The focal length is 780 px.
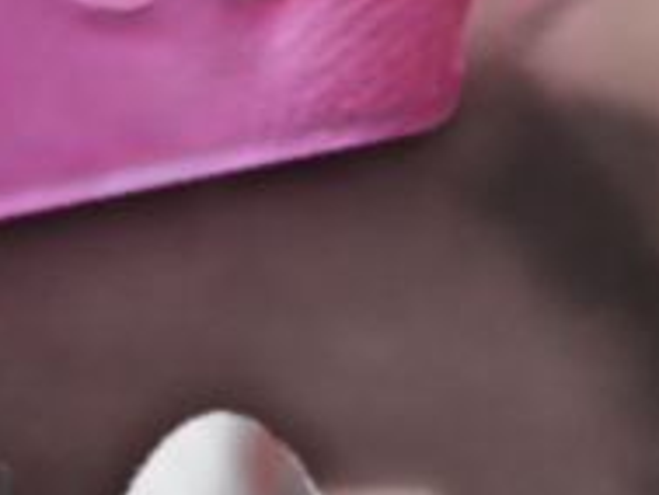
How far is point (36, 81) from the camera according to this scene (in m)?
0.11

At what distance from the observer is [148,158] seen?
132 mm

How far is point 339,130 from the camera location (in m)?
0.14

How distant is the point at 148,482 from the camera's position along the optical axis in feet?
0.38

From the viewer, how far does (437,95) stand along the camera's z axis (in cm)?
13.5
